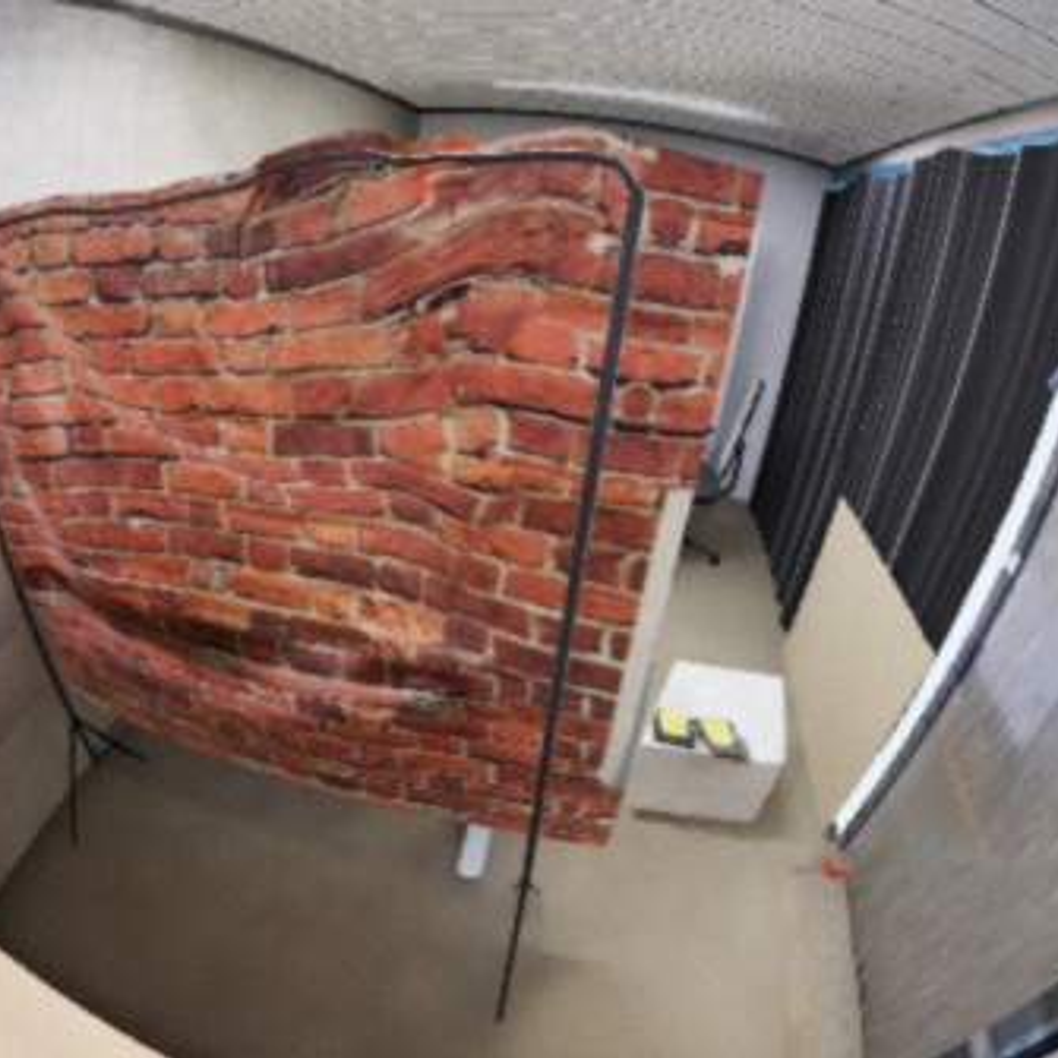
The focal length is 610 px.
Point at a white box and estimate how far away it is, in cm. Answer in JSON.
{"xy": [680, 750], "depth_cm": 177.9}
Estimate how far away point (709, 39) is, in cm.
133.7
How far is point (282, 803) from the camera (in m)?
1.752
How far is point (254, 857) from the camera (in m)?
1.571
